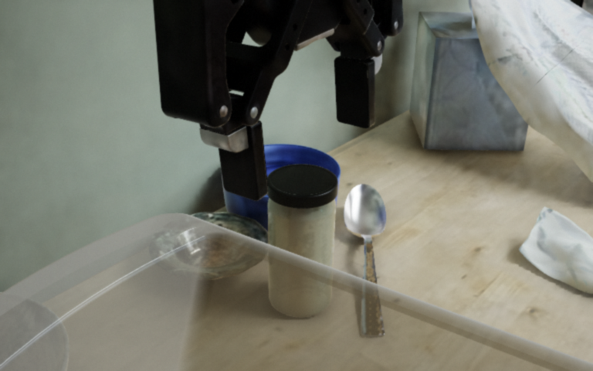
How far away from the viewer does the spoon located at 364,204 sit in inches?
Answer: 23.8 inches
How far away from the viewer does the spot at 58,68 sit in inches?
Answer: 17.5 inches
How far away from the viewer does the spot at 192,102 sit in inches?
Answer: 10.1 inches
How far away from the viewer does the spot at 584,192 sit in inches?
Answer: 25.9 inches
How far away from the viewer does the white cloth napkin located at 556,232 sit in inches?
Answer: 21.6 inches
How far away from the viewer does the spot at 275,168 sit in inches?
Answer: 25.3 inches
